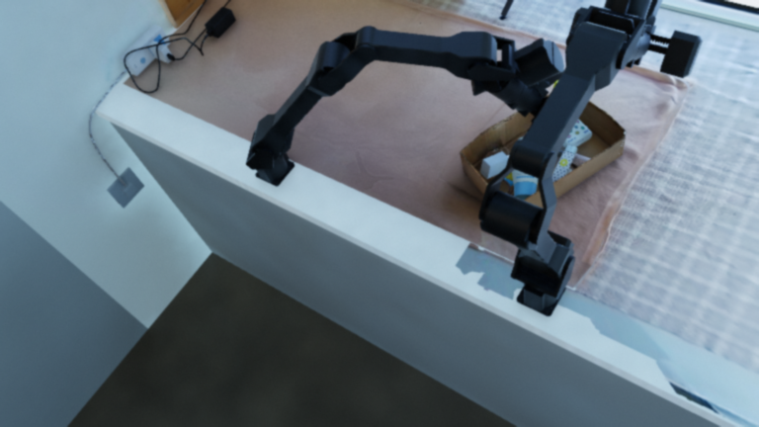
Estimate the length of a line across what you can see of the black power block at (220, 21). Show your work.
True size ≈ 9.9 cm
Edge pixels: (205, 37), (232, 11)
Size in pixels = √((232 − 205)² + (37 − 11)²) = 37 px
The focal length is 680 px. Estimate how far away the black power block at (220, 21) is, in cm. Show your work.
Distance = focal length × true size ÷ size in pixels = 680 × 9.9 ÷ 37 = 181.9 cm
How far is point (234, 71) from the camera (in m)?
1.674
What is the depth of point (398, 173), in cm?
140.5
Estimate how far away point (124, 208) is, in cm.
190.2
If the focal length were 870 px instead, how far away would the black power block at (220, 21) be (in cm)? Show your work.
Distance = focal length × true size ÷ size in pixels = 870 × 9.9 ÷ 37 = 232.8 cm
